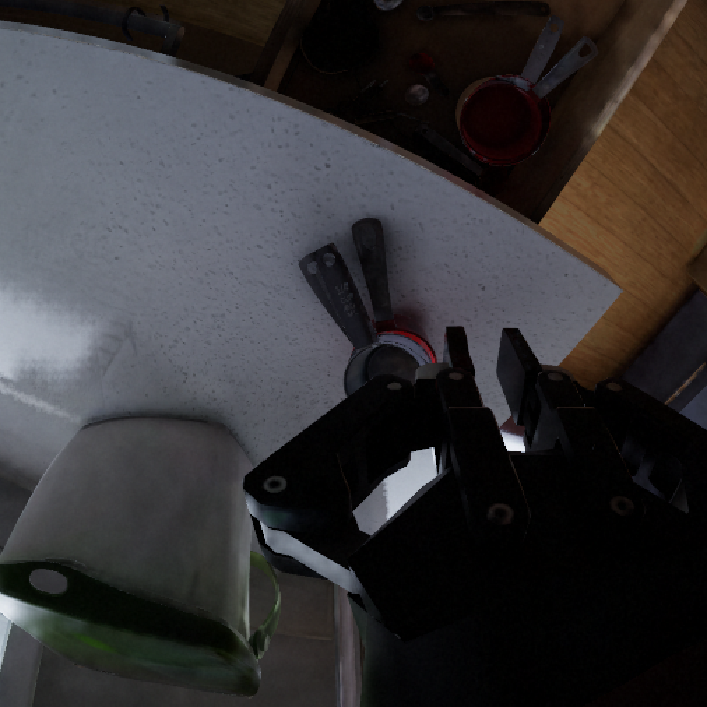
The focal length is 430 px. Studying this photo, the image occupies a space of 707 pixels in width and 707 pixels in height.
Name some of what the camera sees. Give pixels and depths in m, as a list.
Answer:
- red measuring cup [512, 111]: 0.341 m
- white container [152, 549]: 0.268 m

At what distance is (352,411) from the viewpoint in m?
0.111

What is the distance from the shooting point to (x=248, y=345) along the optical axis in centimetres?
34.0

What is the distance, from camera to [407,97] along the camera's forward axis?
0.345 meters

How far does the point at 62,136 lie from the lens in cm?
22.3

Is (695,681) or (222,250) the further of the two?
(222,250)

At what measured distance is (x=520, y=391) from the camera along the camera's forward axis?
0.135 m

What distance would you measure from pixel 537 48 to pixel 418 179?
0.187m

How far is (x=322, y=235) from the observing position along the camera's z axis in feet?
0.918

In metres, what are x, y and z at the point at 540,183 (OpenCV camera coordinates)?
(0.163, -0.152, 0.334)

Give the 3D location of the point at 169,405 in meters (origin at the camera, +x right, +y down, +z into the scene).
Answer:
(-0.178, 0.050, 0.386)

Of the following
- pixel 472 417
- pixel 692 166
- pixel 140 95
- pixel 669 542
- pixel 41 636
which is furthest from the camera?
pixel 692 166

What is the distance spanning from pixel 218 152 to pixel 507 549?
26.3cm

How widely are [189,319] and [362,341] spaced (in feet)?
0.483

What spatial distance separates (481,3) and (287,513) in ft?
1.372

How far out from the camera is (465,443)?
9.1 cm

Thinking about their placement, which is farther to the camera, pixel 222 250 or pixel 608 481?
pixel 222 250

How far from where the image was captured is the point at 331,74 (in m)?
0.336
